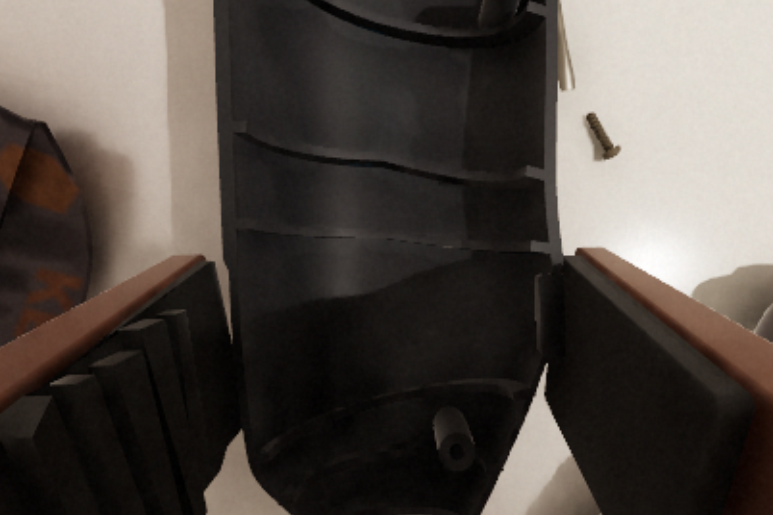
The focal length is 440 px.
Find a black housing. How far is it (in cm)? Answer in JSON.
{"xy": [335, 308], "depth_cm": 7.7}
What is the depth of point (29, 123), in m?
0.087
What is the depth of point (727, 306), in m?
0.119
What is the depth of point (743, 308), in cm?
12.0
